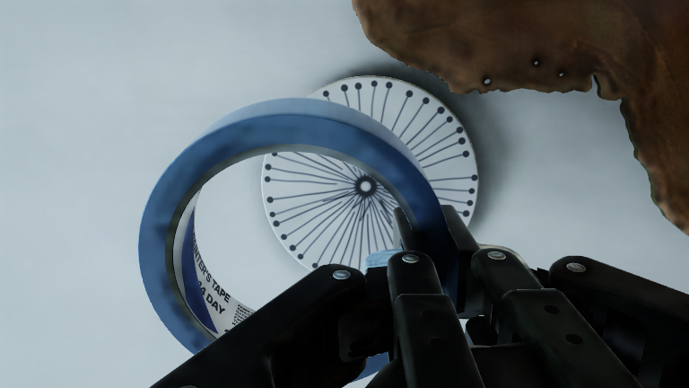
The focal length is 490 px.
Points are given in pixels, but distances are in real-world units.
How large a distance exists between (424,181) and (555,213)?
5.04 inches

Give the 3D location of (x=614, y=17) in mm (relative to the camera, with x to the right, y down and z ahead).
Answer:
(100, -66, 183)

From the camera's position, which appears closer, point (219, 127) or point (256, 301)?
point (219, 127)

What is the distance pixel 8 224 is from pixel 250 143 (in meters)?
0.190

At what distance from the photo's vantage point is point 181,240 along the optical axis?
156 millimetres

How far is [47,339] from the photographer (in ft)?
0.879

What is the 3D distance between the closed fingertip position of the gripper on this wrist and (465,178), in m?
0.067

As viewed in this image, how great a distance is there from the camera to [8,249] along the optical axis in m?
0.255

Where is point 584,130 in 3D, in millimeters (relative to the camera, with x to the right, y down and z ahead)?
(112, -29, 229)

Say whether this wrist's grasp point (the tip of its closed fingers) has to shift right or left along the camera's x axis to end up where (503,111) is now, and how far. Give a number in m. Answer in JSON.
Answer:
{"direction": "right", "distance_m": 0.046}

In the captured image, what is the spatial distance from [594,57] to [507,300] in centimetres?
11.8

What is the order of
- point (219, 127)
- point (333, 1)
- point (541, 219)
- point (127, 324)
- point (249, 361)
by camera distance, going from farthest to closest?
point (127, 324)
point (541, 219)
point (333, 1)
point (219, 127)
point (249, 361)

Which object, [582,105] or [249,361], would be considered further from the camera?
[582,105]

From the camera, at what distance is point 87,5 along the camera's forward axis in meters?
0.224

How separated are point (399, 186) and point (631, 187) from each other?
15.3cm

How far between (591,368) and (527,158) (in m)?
0.166

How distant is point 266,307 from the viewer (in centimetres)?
10.8

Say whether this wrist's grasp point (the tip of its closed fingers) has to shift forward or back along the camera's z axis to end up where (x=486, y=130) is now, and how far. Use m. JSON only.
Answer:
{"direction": "forward", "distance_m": 0.059}

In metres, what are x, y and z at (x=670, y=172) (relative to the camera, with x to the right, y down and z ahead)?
(0.123, -0.008, 0.186)

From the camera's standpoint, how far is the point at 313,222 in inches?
9.33

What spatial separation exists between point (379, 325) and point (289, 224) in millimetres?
123

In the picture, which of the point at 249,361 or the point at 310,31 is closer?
the point at 249,361

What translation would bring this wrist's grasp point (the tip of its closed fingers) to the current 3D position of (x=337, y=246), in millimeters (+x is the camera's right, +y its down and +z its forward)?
(-31, 12, 68)

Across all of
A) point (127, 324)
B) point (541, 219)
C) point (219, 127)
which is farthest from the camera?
point (127, 324)

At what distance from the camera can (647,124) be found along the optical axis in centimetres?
18.2

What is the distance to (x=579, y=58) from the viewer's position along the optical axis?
0.177 metres

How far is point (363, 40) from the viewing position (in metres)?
0.223
